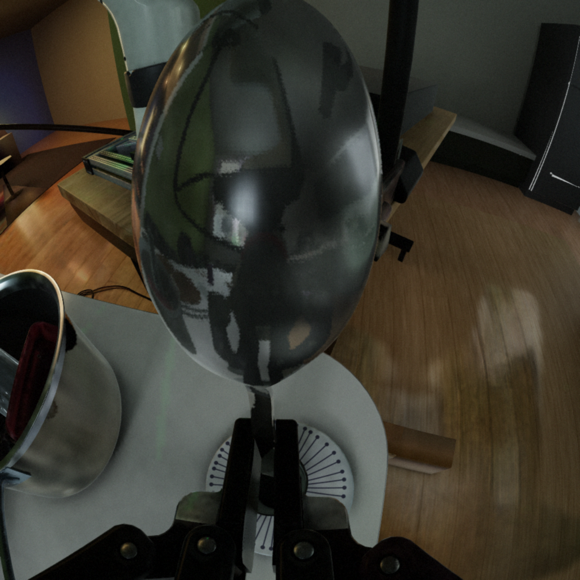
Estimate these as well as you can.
By my estimate, the teaspoon at (x=301, y=195) is 0.024m from the camera.
Measured from the camera, pixel (x=432, y=425) is 0.862m away.
The z-distance from the camera to the brown carton at (x=401, y=448) is 0.694m.
From the viewpoint of this photo, pixel (x=186, y=312) is 0.032m away.
The camera's distance to pixel (x=77, y=540) comes out to 0.126m.
Of pixel (x=48, y=484) and pixel (x=362, y=302), the one in front from the camera's view is pixel (x=48, y=484).
From the viewpoint of this photo, pixel (x=538, y=294) is 1.247m away.
